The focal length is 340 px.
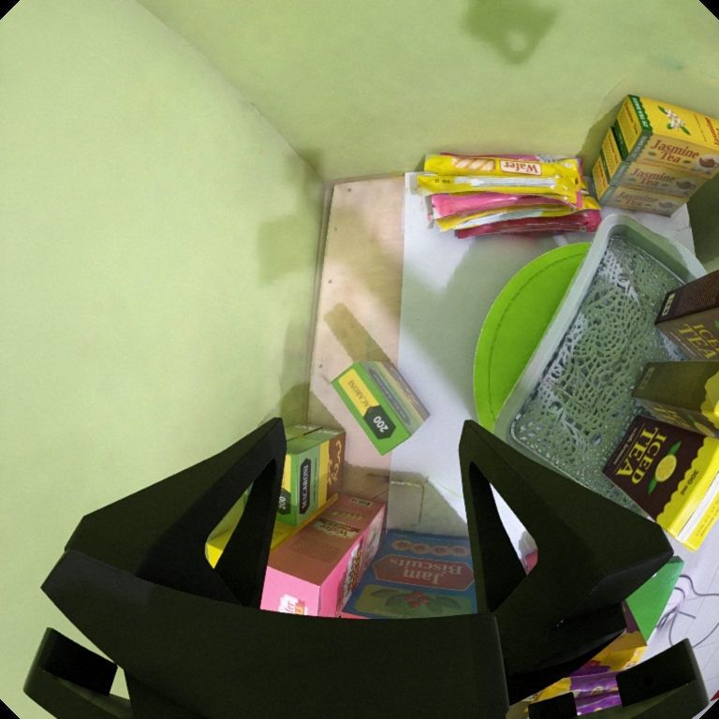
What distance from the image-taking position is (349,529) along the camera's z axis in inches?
14.69

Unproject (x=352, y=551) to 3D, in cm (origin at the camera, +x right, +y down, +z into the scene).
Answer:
(-0.8, 21.5, 33.9)

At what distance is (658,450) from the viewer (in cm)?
16.9

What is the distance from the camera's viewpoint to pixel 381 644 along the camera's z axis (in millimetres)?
31

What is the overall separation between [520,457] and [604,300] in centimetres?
25.0

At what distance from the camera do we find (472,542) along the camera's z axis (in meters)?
0.092

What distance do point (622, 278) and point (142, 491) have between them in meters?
0.432

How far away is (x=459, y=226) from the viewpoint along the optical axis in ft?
1.347

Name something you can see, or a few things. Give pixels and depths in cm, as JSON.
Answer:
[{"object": "drink carton", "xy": [686, 486], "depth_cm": 12.2}, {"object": "perforated plastic container", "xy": [625, 229], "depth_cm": 22.5}, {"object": "tea box", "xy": [614, 167], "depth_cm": 28.2}]

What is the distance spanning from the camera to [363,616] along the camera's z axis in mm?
268

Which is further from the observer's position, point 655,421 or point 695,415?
point 655,421

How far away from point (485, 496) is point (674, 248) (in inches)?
12.01

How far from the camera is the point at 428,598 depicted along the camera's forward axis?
293mm

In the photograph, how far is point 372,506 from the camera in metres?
0.446

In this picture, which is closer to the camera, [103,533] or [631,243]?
[103,533]

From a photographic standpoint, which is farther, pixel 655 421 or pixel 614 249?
pixel 614 249

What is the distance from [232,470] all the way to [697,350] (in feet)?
1.109

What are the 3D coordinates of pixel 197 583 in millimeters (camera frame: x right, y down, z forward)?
(-32, 44, 51)
